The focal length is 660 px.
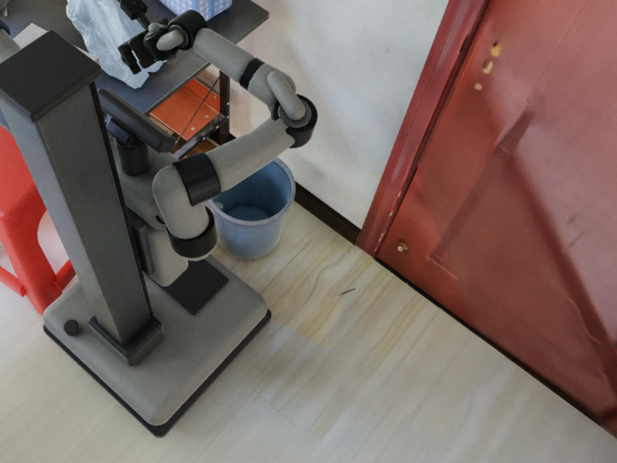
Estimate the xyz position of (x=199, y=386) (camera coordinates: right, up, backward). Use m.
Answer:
(-0.300, -0.426, -1.807)

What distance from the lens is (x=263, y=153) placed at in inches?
47.82

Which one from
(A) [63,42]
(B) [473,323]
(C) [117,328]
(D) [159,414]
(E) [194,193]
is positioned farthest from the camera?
(B) [473,323]

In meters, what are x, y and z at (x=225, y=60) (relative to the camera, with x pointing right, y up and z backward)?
(-0.160, 0.331, -1.273)

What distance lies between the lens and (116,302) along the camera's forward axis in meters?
1.485

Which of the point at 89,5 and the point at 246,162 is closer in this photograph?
the point at 246,162

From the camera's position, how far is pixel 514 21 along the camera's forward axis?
130.9cm

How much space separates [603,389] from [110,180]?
1509 millimetres

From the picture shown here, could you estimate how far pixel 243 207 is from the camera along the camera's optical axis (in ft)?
7.438

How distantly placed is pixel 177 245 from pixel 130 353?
21.48 inches

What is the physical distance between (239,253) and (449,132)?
823 mm

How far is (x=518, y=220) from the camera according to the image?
1.679m

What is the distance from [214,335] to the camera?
183.1 cm

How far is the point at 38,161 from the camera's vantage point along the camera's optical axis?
1.025 m

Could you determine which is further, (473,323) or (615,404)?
(473,323)

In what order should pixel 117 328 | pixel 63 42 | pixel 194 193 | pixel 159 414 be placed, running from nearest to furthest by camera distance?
1. pixel 63 42
2. pixel 194 193
3. pixel 117 328
4. pixel 159 414

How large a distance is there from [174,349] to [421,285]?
32.84 inches

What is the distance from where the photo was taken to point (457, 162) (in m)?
1.676

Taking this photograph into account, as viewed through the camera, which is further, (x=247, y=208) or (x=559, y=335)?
(x=247, y=208)

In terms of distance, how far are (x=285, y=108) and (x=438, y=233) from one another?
83.9 centimetres

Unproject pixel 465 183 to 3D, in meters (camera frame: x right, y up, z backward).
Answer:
(0.400, 0.122, -1.709)

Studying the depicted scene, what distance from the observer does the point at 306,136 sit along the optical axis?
4.127ft

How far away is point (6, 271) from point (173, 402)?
665 millimetres
